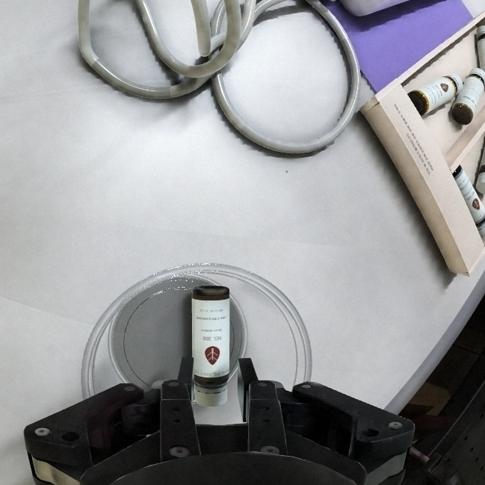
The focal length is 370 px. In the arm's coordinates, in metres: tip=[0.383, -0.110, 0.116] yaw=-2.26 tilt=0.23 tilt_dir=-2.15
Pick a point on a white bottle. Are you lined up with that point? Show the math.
White bottle: at (214, 297)
Going straight down, the gripper lands at: (206, 361)
Offset right in the image ~ 0.005 m
Offset up in the image ~ 0.040 m
Image right, in the arm's axes = (cos(yaw), sin(yaw)) = (cos(-2.26), sin(-2.26)) = (-0.636, -0.772)
Image up, in the arm's axes = (-sin(yaw), cos(yaw)) = (0.772, -0.636)
Move = offset right * image right + offset up * image up = 0.005 * (-0.636, -0.772) + 0.040 * (0.772, -0.636) = (0.028, -0.029) m
New position = tip + move = (0.383, -0.110) + (0.028, -0.029) = (0.411, -0.139) m
Distance to move = sqrt(0.028**2 + (-0.029)**2) = 0.040 m
Lined up (within 0.02 m)? 0.040 >= 0.02, so no
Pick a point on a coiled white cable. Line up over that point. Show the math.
Coiled white cable: at (211, 68)
Going straight down, the gripper lands at: (206, 361)
Offset right in the image ~ 0.000 m
Offset up in the image ~ 0.179 m
Image right, in the arm's axes = (cos(yaw), sin(yaw)) = (cos(-2.26), sin(-2.26)) = (-0.636, -0.772)
Image up, in the arm's axes = (-sin(yaw), cos(yaw)) = (0.772, -0.636)
Move = offset right * image right + offset up * image up = 0.000 * (-0.636, -0.772) + 0.179 * (0.772, -0.636) = (0.138, -0.114) m
New position = tip + move = (0.383, -0.110) + (0.138, -0.114) = (0.521, -0.224) m
Distance to move = sqrt(0.138**2 + (-0.114)**2) = 0.179 m
Lined up to begin with (within 0.02 m)? 0.179 >= 0.02, so no
